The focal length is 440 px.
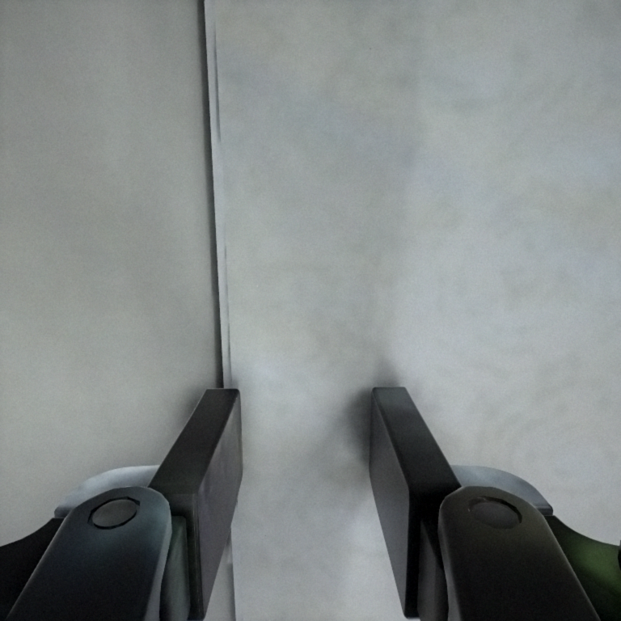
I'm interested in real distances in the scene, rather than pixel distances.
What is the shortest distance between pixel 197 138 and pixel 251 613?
0.11 metres

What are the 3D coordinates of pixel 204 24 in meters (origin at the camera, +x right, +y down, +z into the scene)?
(-0.020, -0.053, 0.082)

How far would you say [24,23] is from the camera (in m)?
0.08

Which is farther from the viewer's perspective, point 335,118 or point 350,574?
point 350,574

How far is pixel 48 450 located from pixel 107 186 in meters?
0.06

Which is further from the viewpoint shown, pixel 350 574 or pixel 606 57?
pixel 350 574

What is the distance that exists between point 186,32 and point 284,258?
46 mm

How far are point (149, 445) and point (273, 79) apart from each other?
82mm

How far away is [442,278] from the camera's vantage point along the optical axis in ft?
0.30

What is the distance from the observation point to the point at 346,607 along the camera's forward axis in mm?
107

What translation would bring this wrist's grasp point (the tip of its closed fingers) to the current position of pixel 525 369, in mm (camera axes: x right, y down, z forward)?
(48, -14, 0)

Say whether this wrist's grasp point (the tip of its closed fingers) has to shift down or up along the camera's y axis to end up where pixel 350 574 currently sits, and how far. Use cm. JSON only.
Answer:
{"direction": "down", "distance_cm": 3.6}

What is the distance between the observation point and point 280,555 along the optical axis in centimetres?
10.3

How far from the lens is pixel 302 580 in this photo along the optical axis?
10.5cm

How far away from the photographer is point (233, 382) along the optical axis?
3.68 inches

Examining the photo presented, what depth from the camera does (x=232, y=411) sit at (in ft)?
0.27

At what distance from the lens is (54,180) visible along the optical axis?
3.44 inches

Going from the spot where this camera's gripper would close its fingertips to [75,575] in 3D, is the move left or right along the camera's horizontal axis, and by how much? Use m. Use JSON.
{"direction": "left", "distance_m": 0.021}

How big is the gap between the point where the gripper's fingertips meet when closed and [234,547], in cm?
3.4

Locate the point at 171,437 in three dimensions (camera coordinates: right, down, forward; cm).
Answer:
(-3.2, 2.9, 10.0)

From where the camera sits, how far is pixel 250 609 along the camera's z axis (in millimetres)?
106

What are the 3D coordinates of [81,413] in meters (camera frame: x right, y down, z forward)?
(-0.051, 0.023, 0.098)
